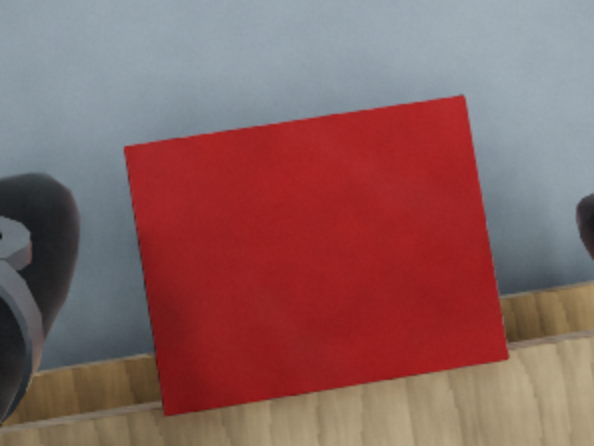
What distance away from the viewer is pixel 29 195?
131 mm

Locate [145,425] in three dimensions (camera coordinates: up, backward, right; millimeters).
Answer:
(-23, -153, -17)

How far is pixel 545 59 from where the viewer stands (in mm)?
200

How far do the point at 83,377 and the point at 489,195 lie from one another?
64 millimetres

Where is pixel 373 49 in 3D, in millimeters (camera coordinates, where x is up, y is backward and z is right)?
(26, -197, 11)

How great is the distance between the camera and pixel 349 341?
0.154 metres

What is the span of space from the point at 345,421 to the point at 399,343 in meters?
0.011

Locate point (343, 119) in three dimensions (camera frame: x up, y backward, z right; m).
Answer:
(0.012, -0.155, 0.005)

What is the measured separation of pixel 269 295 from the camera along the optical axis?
15.3 cm

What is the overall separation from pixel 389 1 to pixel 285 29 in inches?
0.63

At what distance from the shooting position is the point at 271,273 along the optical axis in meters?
0.153

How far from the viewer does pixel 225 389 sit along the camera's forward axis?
152mm

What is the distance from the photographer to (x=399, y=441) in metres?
0.156

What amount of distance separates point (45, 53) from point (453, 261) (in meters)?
0.071

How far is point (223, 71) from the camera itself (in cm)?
19.4

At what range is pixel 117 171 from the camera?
0.631ft

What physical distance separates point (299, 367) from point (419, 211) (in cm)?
2.3
